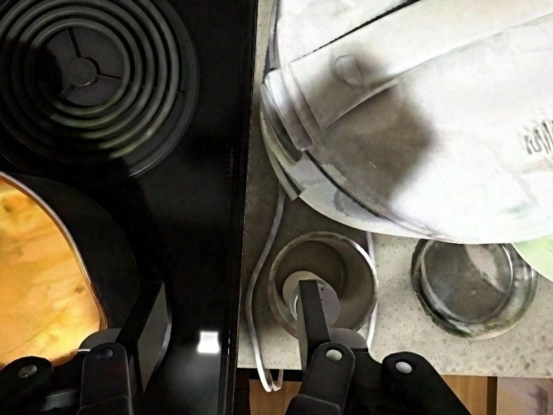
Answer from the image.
Query: Estimate the camera's range to the surface at (46, 158).
(A) 201 millimeters (B) 878 millimeters (C) 96 millimeters (D) 420 millimeters
Result: D
Query: whether the surface at (122, 152) is farther from the viewer than the surface at (500, 199)
(A) No (B) Yes
Result: B
Query: how far away is the surface at (545, 184) from the camera in this shot
(A) 249 millimeters (B) 129 millimeters (C) 67 millimeters
Result: A
Query: Estimate, in the real 3D scene, the distance from the surface at (545, 184) to the surface at (493, 321).
(A) 518 millimeters (B) 291 millimeters (C) 923 millimeters
Result: B
